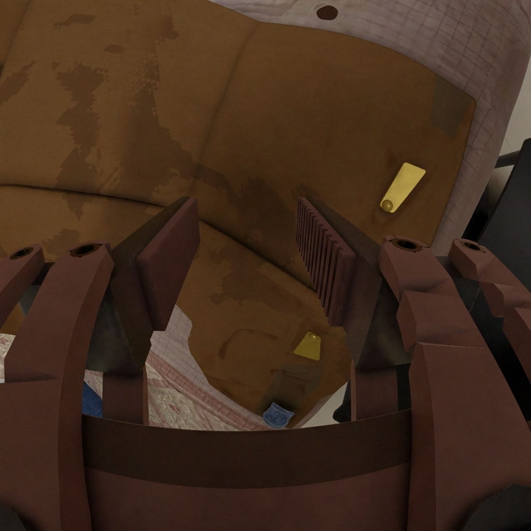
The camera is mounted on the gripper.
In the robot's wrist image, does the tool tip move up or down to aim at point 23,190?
up

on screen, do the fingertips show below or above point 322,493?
above

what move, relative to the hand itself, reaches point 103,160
left by 14.6 cm, up by 2.7 cm, forward by 14.9 cm

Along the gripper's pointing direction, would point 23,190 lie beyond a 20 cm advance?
no

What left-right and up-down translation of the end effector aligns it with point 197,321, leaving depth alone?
left by 6.9 cm, down by 17.7 cm

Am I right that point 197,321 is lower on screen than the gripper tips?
yes

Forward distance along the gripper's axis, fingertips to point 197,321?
15.7 cm

